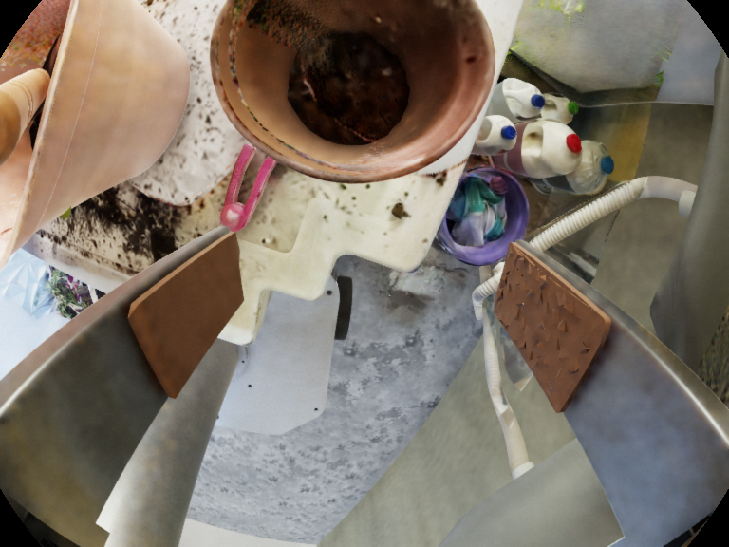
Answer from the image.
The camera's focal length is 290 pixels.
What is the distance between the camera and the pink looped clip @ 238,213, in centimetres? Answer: 18cm
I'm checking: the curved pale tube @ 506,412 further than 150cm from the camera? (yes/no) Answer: No
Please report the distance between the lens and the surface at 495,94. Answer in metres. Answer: 0.62m
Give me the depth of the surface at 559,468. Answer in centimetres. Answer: 25cm
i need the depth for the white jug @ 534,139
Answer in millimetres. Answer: 589mm
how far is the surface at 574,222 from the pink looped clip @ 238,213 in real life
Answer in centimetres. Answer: 65cm
